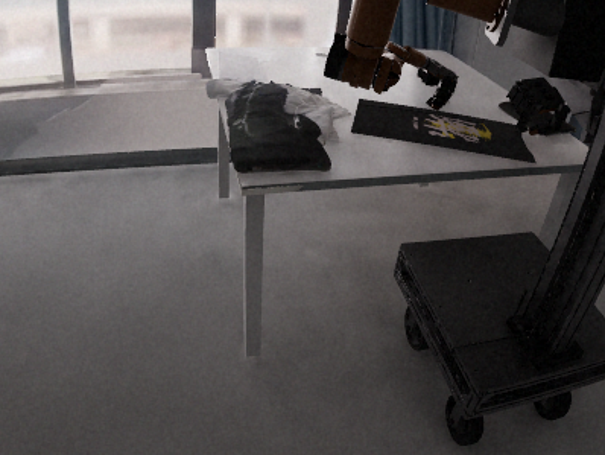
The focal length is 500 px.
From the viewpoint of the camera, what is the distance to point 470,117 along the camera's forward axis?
1627mm

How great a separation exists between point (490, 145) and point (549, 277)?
0.492 metres

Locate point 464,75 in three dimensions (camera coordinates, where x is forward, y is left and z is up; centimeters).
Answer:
(207.8, -72.2, 67.1)

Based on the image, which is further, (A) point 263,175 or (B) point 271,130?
(B) point 271,130

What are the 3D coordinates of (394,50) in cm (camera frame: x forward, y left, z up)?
(137.8, -26.8, 51.2)

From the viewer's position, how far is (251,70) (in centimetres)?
187.2

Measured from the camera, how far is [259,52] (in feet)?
6.890

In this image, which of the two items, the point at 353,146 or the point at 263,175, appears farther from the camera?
the point at 353,146

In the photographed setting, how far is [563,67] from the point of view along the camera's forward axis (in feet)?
3.065

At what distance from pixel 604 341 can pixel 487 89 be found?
3.798ft

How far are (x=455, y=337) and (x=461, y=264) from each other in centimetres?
32.6

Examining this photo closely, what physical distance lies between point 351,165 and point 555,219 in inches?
34.05

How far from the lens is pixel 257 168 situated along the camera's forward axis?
3.948ft

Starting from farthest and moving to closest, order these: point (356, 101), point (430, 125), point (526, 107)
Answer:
1. point (356, 101)
2. point (430, 125)
3. point (526, 107)

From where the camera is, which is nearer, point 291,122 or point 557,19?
point 557,19

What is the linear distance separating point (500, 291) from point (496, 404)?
0.366 m

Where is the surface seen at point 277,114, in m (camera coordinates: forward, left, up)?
(1.422, 0.073, 0.324)

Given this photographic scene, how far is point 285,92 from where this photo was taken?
58.24 inches

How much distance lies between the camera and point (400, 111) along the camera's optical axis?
161.9cm

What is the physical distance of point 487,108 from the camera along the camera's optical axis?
5.721 ft

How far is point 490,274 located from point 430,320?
243 millimetres

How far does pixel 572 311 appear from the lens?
3.601 feet

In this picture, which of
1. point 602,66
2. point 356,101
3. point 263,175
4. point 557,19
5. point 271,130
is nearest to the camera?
point 557,19
